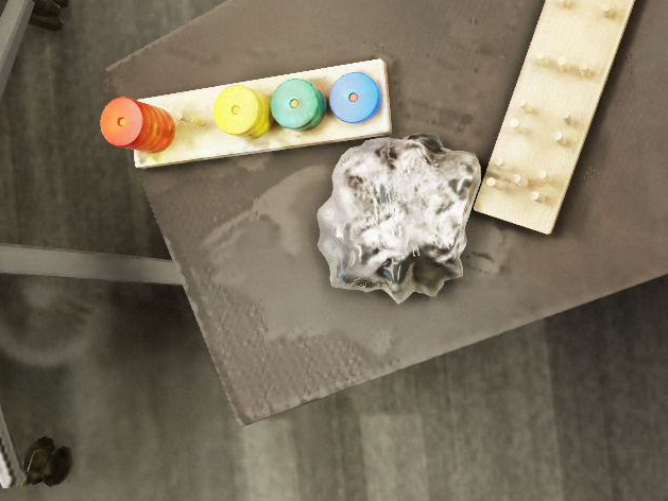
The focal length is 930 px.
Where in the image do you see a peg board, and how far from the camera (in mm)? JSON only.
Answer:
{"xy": [543, 175], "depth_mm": 587}

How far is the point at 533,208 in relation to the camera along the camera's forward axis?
0.632 metres

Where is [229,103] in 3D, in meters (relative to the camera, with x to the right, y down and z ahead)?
(-0.075, -0.106, 0.667)

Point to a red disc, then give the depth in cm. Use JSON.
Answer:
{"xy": [125, 133], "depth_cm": 67.0}

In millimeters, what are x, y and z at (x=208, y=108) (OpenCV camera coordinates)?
(-96, -108, 706)

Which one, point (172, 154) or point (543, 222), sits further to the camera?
point (172, 154)

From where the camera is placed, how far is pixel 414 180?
63.0 centimetres

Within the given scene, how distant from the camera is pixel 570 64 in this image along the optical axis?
625mm

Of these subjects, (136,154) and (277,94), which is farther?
(136,154)

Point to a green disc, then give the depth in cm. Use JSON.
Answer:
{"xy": [298, 88], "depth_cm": 66.2}

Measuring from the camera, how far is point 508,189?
0.637 m

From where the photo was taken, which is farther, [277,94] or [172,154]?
[172,154]

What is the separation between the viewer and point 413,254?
0.638 metres

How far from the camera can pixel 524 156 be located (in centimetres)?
63.4

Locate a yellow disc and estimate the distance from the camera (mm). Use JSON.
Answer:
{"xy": [240, 127], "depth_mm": 664}

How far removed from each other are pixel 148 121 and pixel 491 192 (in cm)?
25.0

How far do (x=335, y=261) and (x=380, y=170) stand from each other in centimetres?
7.6

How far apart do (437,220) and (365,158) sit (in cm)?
6.5

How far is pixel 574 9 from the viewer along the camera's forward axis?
2.050 feet

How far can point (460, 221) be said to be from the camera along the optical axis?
628 mm

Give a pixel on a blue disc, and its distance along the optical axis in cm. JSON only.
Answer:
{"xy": [367, 108], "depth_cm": 65.7}

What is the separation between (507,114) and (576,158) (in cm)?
5.5
